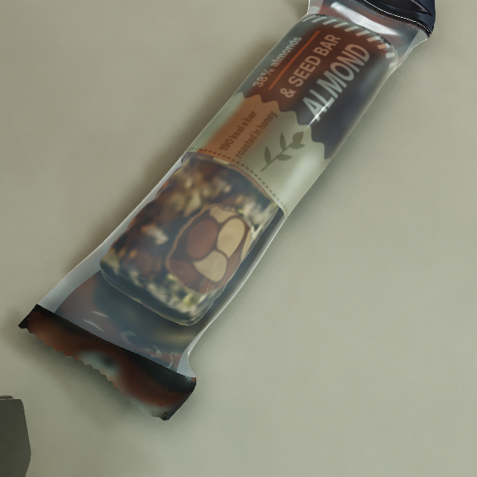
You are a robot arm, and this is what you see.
- the spot at (x=384, y=436) vertical displacement from TCP boresight, wrist camera: down by 53 millimeters
- finger-to-spot at (x=411, y=260) gap: 106 millimeters
- the spot at (x=384, y=436) sideways distance from gripper: right by 29 millimeters
- gripper advance to level with the spot at (x=384, y=436): 50 millimeters
